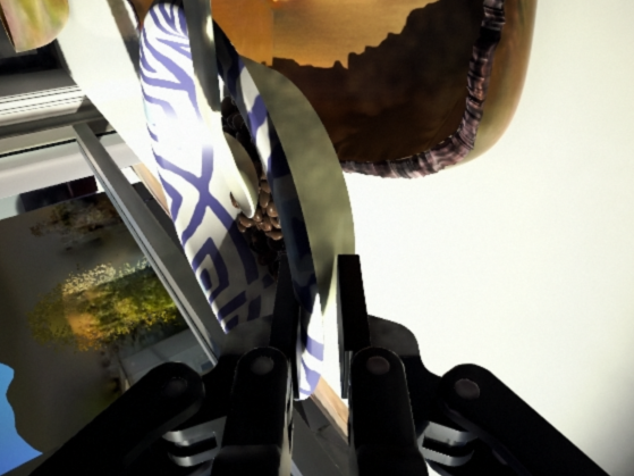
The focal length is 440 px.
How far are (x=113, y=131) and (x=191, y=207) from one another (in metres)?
1.553

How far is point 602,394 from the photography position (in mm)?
234

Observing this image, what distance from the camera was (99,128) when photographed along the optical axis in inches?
61.09

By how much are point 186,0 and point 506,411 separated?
0.362 feet

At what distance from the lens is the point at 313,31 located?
0.306m

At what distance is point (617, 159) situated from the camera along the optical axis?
19.0cm

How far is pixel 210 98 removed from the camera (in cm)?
12.1

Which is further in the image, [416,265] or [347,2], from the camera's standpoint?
[416,265]

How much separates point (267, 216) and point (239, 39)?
0.882 feet

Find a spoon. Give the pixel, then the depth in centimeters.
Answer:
[210,103], 12.3 centimeters

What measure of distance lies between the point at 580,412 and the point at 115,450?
260 mm

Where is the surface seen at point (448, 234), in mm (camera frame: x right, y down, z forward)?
(87, -2, 288)

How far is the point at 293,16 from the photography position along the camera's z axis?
32.0 cm

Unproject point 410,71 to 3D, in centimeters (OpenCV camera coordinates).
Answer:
(5.2, -9.3, 24.6)

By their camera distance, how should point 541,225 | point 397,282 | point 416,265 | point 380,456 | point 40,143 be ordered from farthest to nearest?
point 40,143 > point 397,282 > point 416,265 > point 541,225 > point 380,456

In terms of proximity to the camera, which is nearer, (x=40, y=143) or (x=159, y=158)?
(x=159, y=158)

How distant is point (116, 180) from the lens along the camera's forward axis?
1.200 m

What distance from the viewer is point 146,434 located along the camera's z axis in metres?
0.085
